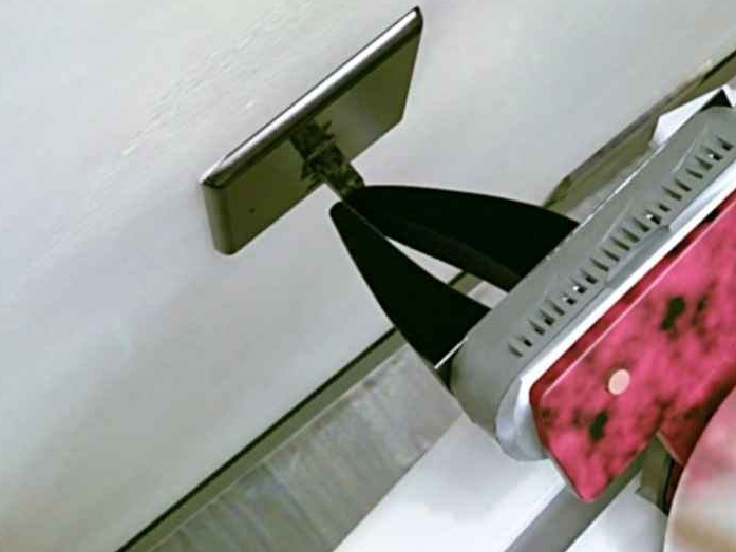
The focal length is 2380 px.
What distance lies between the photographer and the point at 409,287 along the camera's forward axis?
593 millimetres

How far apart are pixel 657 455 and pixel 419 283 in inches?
4.38

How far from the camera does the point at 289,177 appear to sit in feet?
2.109

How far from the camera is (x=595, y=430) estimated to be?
471 millimetres

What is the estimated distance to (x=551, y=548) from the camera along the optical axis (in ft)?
1.675

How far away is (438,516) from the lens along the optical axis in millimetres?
529

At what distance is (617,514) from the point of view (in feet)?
1.653

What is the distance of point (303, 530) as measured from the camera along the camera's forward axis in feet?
5.001

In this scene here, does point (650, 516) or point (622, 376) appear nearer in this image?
point (622, 376)

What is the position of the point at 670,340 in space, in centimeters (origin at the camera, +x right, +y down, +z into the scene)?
(6.0, 1.3, 47.4)

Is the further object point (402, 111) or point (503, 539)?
point (402, 111)

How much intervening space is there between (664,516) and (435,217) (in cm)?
13.4

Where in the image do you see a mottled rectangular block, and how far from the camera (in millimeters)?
(325,160), 636 millimeters

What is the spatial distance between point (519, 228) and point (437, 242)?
33 mm

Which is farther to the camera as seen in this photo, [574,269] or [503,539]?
[503,539]

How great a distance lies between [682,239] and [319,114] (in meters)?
0.146

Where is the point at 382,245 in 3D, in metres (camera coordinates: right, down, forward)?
(0.004, -0.008, 0.610)

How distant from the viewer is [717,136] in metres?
0.481
